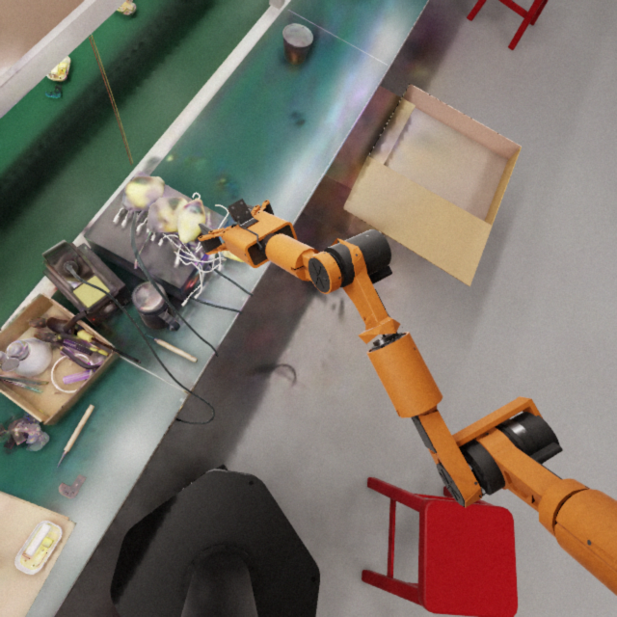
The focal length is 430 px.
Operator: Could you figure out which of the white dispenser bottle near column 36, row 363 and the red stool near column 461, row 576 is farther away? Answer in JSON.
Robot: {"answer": "red stool"}
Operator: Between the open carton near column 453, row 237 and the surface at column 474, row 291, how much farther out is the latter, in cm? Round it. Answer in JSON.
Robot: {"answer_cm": 36}
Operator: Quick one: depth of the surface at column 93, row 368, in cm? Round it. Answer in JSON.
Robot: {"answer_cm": 91}
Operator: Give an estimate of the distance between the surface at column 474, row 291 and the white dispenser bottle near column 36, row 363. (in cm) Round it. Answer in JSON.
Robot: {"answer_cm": 180}
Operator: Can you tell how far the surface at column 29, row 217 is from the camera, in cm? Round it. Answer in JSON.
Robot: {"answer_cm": 102}
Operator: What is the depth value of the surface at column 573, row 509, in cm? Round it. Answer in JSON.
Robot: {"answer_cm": 38}
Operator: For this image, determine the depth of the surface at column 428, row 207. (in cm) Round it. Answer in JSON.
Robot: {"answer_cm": 171}
